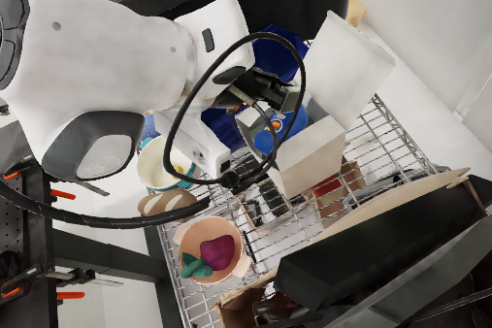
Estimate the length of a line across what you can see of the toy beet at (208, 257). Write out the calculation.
Actual size ≈ 9.2 cm
Edges: (184, 265), (234, 250)
Size in pixels = √((234 - 184)² + (265 - 250)²) = 52 px
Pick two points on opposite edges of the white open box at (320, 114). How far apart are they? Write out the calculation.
Actual size ≈ 27.2 cm
Edges: (281, 190), (363, 34)
Size in pixels = √((363 - 281)² + (190 - 34)²) = 176 px
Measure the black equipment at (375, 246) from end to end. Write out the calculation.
Actual size ≈ 23.5 cm
Edges: (281, 292), (474, 199)
Size in pixels = √((474 - 281)² + (292 - 199)²) = 214 px
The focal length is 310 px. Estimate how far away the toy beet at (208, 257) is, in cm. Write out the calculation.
Depth = focal length · actual size / size in pixels = 310 · 9.2 / 52 = 54.8 cm
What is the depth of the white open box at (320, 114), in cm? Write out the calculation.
Depth = focal length · actual size / size in pixels = 310 · 27.2 / 176 = 47.9 cm
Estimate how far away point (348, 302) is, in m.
0.36
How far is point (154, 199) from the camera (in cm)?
60.3
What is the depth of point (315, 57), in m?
0.51
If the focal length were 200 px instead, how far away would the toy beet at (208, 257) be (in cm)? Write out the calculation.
Depth = focal length · actual size / size in pixels = 200 · 9.2 / 52 = 35.4 cm
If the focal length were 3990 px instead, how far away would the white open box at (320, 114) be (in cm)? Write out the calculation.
Depth = focal length · actual size / size in pixels = 3990 · 27.2 / 176 = 616.6 cm
